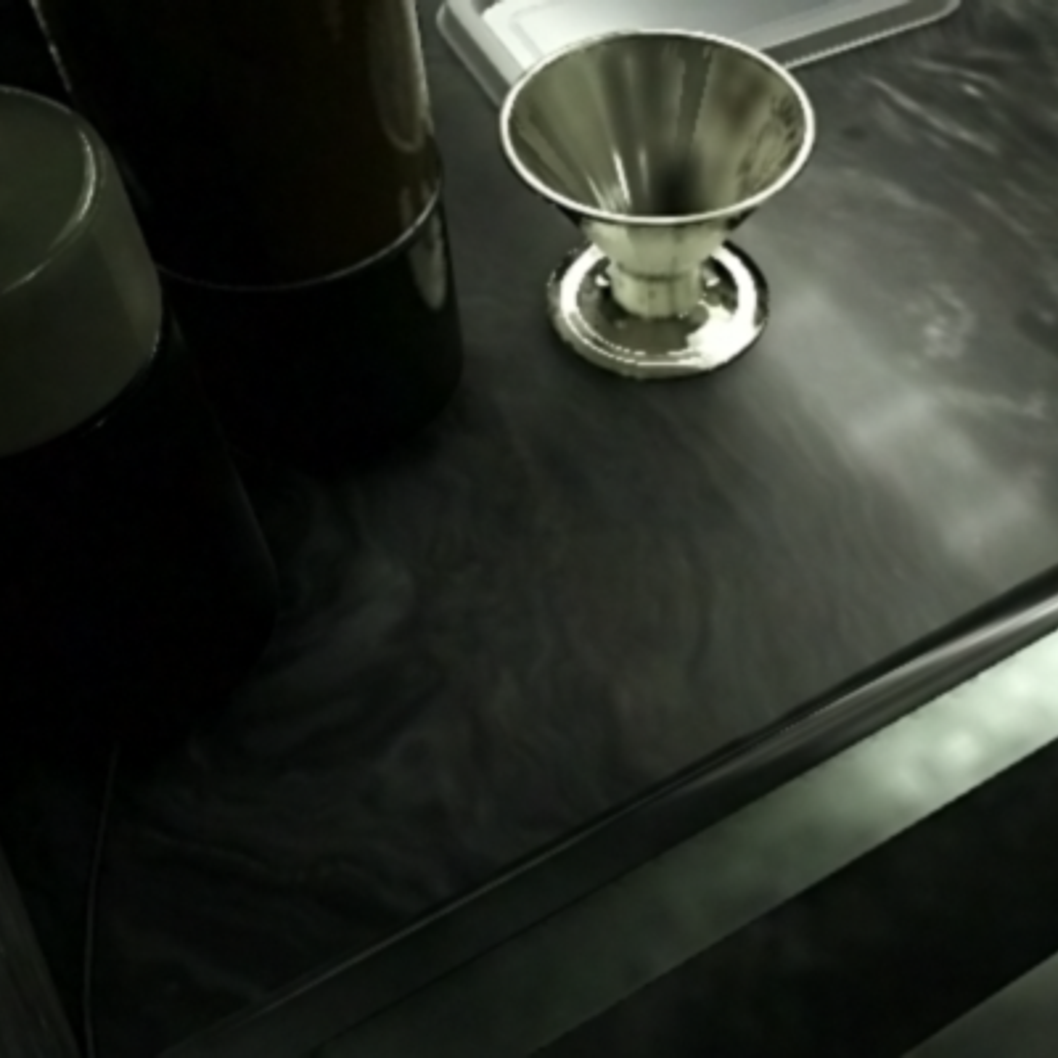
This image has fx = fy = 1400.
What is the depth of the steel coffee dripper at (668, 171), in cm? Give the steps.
Physical size: about 12.5 cm
Endpoints: (629, 29), (723, 367)
Size in the image = sqrt((723 - 629)^2 + (367 - 29)^2) = 351 px
Distance from the camera = focal length * physical size / size in the image = 1400 * 12.5 / 351 = 49.9 cm
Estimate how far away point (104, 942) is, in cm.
38.6
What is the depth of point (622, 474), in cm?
48.8
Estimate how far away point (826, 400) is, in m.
0.51
